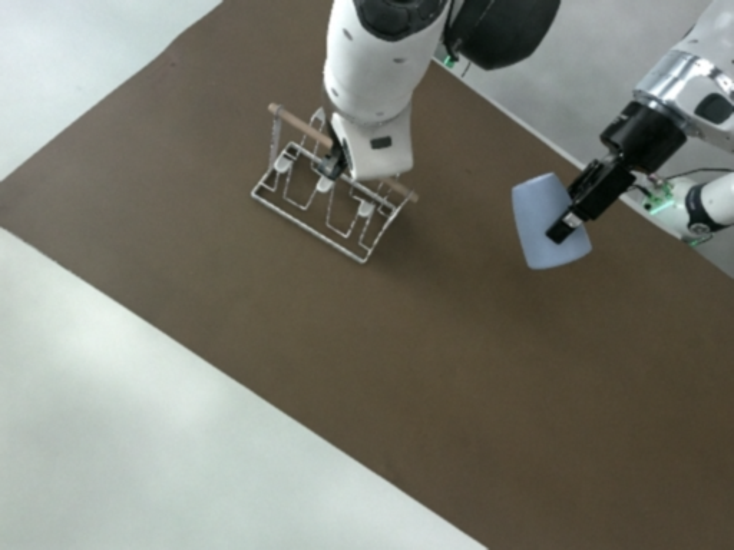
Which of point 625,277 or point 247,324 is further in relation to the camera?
point 625,277

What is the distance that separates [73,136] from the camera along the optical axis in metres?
0.691

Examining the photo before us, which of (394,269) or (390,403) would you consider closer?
(390,403)

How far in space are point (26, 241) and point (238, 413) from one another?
40.2 cm

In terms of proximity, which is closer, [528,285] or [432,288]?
[432,288]

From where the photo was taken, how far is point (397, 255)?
790 mm

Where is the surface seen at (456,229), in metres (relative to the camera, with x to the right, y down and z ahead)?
(0.177, -0.089, 0.842)

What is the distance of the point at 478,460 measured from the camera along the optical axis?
2.354 ft

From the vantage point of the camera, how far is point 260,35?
84.7 centimetres

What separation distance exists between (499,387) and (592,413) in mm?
198

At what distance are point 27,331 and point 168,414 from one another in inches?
8.87

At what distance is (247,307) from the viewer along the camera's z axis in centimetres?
68.7

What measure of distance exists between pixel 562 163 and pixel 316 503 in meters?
0.858

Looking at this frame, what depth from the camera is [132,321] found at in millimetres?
637

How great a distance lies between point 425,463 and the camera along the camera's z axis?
2.269 ft

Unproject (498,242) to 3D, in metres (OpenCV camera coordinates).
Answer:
(0.264, -0.065, 0.860)

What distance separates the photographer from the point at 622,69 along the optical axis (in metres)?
1.332
